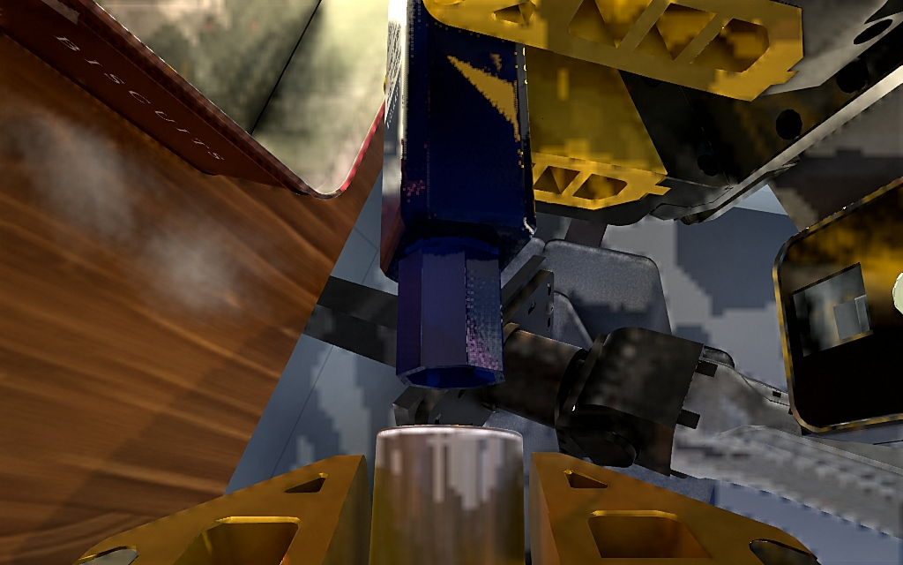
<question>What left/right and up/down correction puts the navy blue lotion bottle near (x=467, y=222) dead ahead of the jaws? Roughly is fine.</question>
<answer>0 centimetres to the right, 4 centimetres up</answer>
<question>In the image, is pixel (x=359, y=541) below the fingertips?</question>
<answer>yes</answer>
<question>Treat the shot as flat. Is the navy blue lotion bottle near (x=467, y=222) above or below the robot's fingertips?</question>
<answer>above</answer>
